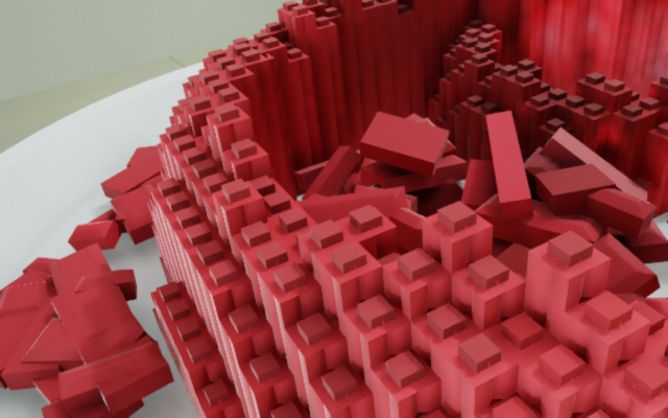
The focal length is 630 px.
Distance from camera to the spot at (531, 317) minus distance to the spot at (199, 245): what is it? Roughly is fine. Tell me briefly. Looks like -0.04 m.
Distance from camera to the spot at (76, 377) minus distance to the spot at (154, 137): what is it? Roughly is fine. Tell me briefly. Looks like -0.14 m.
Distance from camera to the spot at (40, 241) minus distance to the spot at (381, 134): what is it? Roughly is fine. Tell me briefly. Looks like 0.04 m.
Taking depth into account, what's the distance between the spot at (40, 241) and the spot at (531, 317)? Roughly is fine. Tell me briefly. ~0.20 m
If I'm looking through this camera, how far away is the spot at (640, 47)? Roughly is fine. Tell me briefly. I'd say 0.26 m.
